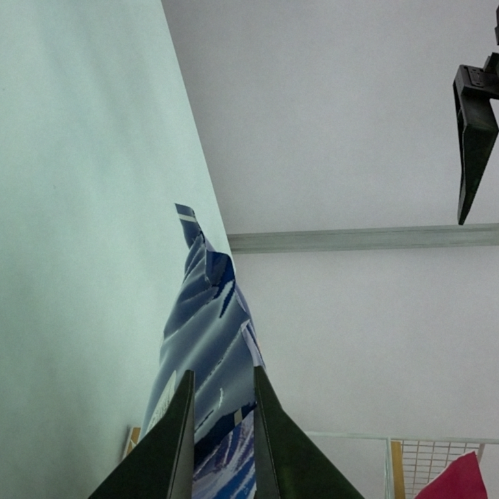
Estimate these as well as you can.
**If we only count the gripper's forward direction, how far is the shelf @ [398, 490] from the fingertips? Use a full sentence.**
The axial distance from the jaws to the shelf @ [398, 490] is 0.209 metres.

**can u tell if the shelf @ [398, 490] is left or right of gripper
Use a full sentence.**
The lateral correction needed for the shelf @ [398, 490] is to the right.

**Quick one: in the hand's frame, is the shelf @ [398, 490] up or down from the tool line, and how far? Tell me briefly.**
It's 0.212 metres down in the gripper's frame.

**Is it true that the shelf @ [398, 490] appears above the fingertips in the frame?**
No.

